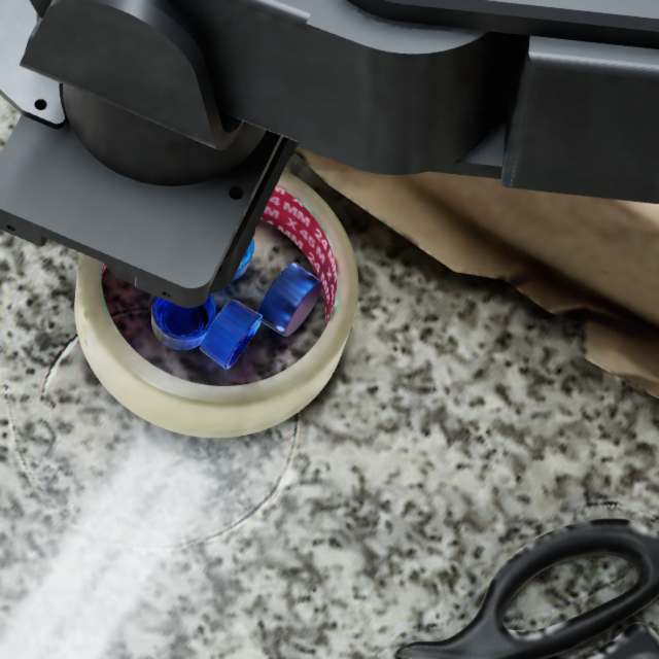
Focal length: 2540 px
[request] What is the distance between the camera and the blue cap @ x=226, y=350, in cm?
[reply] 79.5
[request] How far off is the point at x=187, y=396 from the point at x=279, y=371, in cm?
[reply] 4.7
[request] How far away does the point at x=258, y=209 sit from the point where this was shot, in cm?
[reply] 70.2
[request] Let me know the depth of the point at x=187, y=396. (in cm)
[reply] 77.5
